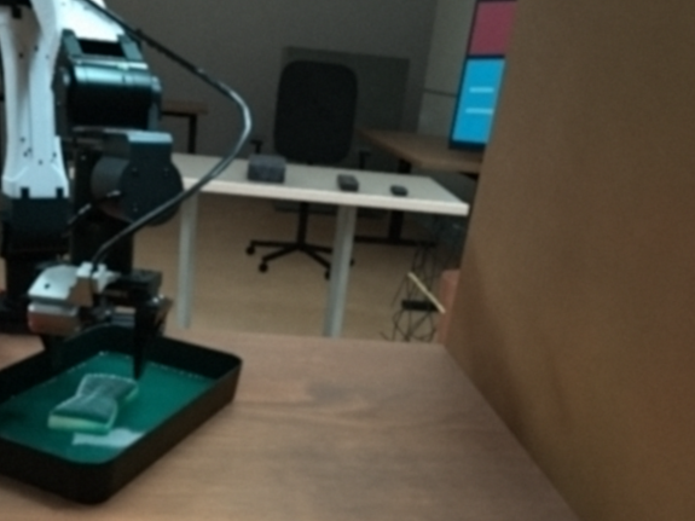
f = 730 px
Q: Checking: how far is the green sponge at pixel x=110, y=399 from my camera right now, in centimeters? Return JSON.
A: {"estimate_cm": 66.6}
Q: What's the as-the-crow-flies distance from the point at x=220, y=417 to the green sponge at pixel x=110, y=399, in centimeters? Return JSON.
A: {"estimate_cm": 11.3}
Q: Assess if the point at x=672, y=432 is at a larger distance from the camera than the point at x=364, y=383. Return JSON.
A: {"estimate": false}
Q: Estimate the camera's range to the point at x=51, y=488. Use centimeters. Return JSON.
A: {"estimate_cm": 54.6}
